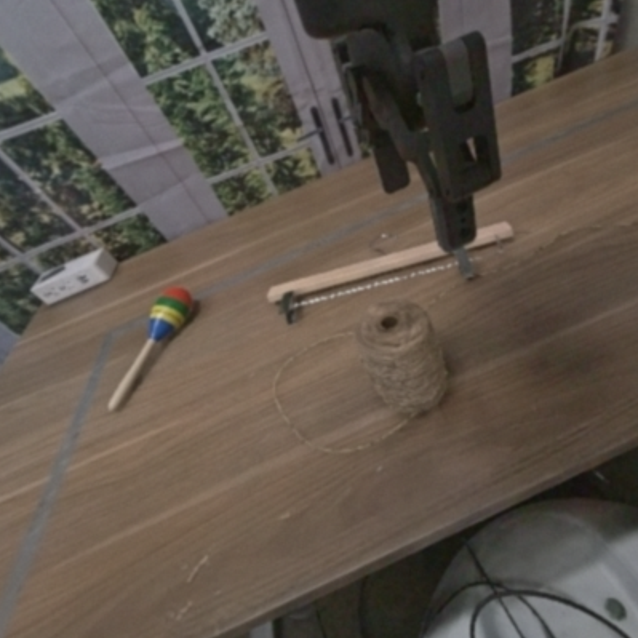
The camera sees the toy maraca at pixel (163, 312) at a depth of 22.8 in.
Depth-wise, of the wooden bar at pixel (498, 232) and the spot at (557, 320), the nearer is the spot at (557, 320).
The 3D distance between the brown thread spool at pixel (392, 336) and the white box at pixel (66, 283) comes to 30.5 in.
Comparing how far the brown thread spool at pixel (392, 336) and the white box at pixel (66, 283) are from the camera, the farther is the white box.
